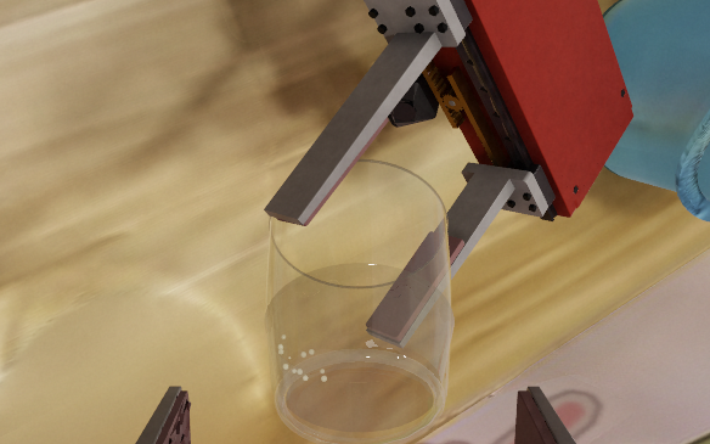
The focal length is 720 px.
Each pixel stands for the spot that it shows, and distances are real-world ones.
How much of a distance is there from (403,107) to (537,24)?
0.230 ft

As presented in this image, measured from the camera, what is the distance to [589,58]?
339 mm

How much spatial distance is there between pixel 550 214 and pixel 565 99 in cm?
5.8

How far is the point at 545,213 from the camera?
357 mm

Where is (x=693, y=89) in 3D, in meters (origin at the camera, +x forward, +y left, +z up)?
(0.442, -0.208, 0.081)

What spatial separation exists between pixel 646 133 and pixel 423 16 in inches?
10.83

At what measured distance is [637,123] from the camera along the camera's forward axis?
493mm

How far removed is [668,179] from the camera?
1.666 ft

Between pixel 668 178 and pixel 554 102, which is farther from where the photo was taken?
pixel 668 178

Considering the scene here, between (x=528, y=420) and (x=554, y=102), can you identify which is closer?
(x=528, y=420)

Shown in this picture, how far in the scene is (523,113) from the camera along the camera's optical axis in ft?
1.021

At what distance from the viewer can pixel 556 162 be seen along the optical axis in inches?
13.20

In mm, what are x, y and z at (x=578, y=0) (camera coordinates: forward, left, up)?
(324, -101, 100)

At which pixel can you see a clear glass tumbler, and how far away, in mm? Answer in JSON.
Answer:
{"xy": [386, 296], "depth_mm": 232}

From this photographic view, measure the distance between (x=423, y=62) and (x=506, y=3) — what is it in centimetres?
4.5

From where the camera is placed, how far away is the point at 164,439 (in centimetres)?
17.9

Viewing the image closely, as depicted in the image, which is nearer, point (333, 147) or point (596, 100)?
point (333, 147)

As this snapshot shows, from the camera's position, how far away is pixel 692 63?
17.42 inches
